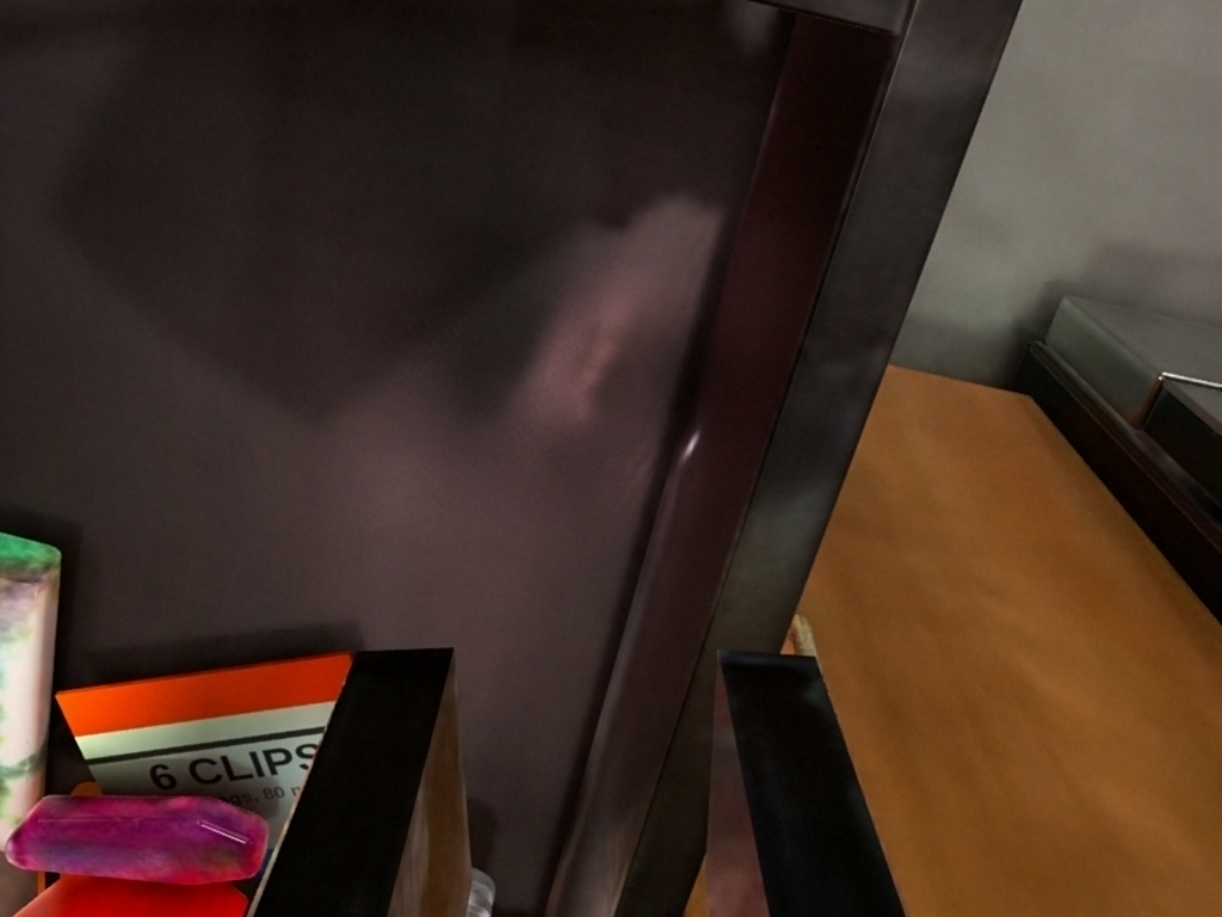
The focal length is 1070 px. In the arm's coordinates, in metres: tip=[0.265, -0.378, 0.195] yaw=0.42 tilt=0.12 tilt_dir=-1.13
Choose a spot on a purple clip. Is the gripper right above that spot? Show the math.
Purple clip: pixel (90, 843)
Spot straight below the gripper: (600, 209)
Error right in the picture ≈ -0.118 m
Error up in the picture ≈ -0.138 m
Picture right, in the arm's axes = (cos(yaw), sin(yaw)) = (cos(0.42), sin(0.42)) = (0.913, 0.408)
Picture up, in the arm's axes = (-sin(yaw), cos(yaw)) = (-0.408, 0.913)
Move = error right · picture right + error up · picture up = -0.118 · (0.913, 0.408) + (-0.138) · (-0.408, 0.913) = (-0.051, -0.174) m
New position = tip + move = (0.265, -0.378) + (-0.051, -0.174) = (0.214, -0.552) m
Distance to move = √((-0.051)² + (-0.174)²) = 0.181 m
Lined up (within 0.02 m)? 0.181 ≥ 0.02, so no
